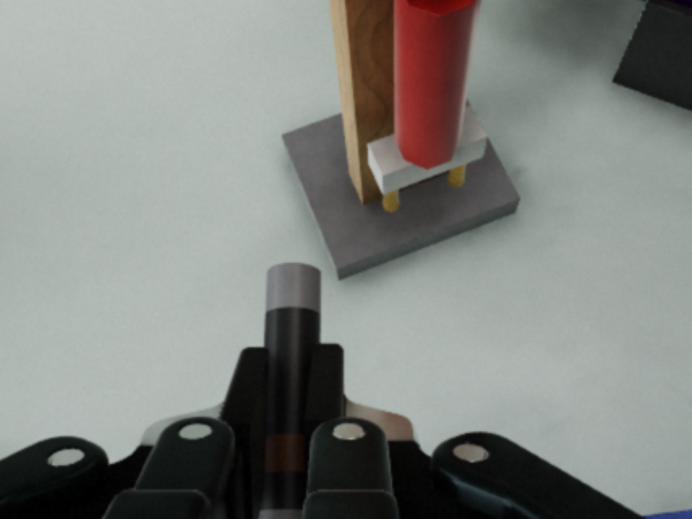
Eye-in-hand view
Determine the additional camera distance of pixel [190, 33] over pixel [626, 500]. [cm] 7.8 cm
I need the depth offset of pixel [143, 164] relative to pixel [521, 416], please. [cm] 4.4 cm
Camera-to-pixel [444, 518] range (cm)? 11.4 cm
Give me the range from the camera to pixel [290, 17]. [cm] 33.5 cm
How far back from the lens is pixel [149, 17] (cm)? 33.9 cm
